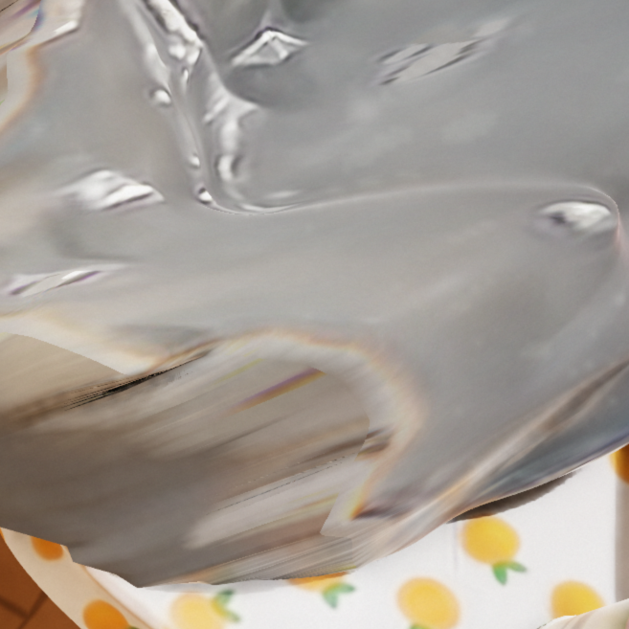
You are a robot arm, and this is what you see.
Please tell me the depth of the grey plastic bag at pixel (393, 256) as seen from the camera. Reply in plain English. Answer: Approximately 191 mm.
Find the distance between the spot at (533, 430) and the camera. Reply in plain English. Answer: 213 mm.
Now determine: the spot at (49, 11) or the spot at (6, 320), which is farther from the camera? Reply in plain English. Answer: The farther one is the spot at (49, 11).
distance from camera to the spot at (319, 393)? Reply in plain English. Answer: Around 184 mm.
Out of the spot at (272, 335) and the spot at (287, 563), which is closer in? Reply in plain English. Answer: The spot at (272, 335), by the look of it.
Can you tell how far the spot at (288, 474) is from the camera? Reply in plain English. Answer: The spot at (288, 474) sits about 200 mm away.
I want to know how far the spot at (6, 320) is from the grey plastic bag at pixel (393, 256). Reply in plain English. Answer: Roughly 97 mm in a straight line.
